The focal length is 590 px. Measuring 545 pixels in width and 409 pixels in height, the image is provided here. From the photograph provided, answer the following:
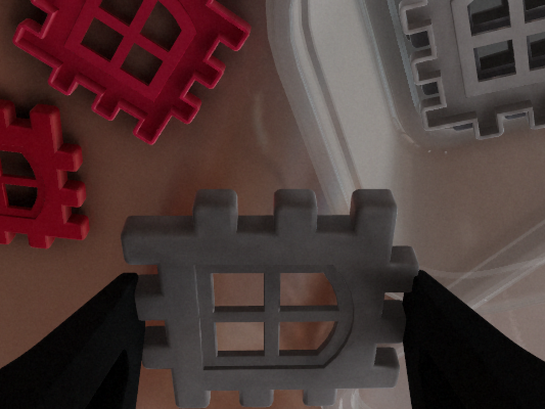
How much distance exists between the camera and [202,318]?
11.6 cm

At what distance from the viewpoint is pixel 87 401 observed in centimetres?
8.5

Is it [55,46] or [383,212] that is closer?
[383,212]

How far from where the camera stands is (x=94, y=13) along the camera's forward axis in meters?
0.166

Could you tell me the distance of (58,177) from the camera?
193 mm

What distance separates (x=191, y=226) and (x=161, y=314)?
0.068 ft

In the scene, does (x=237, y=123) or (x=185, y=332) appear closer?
(x=185, y=332)

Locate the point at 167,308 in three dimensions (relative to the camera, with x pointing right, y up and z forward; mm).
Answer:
(-20, -20, 112)

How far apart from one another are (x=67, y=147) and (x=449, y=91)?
0.118m

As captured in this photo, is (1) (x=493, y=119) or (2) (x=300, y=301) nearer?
(1) (x=493, y=119)

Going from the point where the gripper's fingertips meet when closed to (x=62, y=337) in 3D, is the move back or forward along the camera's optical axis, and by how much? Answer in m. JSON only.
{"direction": "back", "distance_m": 0.033}

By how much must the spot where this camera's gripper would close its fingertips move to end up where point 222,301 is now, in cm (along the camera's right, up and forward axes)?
(-2.0, -1.9, 11.0)

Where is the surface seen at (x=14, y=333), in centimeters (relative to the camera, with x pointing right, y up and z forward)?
(-10.6, -5.3, 24.5)

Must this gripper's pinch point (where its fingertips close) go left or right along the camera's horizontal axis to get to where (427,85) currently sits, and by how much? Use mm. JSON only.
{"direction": "right", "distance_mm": 42}

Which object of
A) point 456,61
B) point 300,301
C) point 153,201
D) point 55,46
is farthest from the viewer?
point 300,301

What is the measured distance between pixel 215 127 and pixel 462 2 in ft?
0.269

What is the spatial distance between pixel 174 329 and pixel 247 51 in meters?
0.090

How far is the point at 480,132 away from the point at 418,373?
80 mm

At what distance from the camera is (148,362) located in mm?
121

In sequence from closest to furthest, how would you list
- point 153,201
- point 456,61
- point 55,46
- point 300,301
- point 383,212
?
point 383,212, point 456,61, point 55,46, point 153,201, point 300,301

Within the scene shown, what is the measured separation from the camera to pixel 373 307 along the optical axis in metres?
0.113

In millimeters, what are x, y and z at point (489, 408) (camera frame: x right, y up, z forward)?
(28, -26, 75)

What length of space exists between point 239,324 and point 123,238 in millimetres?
138

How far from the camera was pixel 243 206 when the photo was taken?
0.664 ft

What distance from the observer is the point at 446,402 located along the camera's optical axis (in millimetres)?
102

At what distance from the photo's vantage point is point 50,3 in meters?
0.166

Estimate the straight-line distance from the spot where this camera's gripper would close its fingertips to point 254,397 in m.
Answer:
0.026
